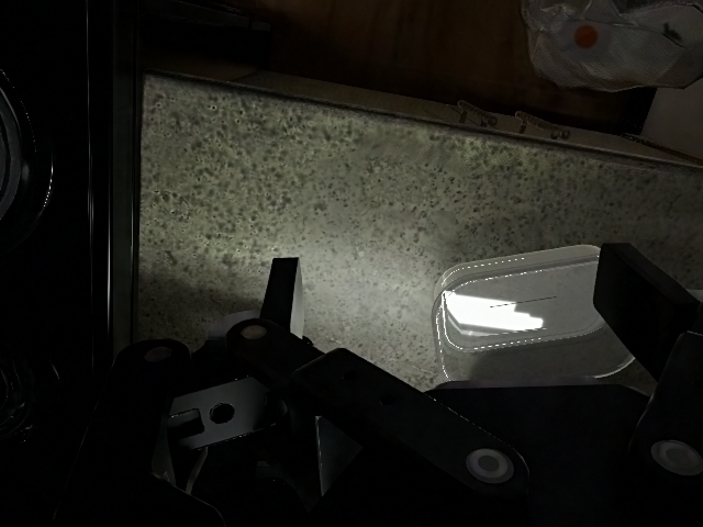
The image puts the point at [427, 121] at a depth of 50.8 centimetres.
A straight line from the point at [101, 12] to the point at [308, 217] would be 24.1 centimetres long.
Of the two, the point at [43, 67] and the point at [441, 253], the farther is the point at [441, 253].
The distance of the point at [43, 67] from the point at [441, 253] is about 38.4 centimetres.
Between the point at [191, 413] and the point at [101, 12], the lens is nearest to the point at [191, 413].
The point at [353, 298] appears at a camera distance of 57.2 centimetres.
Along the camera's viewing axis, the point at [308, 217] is 53.9 centimetres out.
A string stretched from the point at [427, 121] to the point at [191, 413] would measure 44.1 centimetres.
